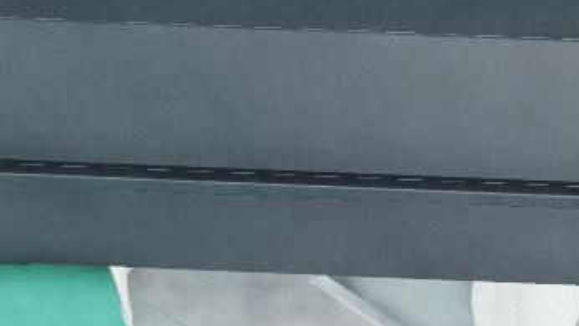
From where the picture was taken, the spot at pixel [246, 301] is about 5in away.
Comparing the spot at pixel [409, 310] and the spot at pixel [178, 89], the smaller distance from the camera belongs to the spot at pixel [178, 89].
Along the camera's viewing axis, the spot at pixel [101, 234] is 3in out.
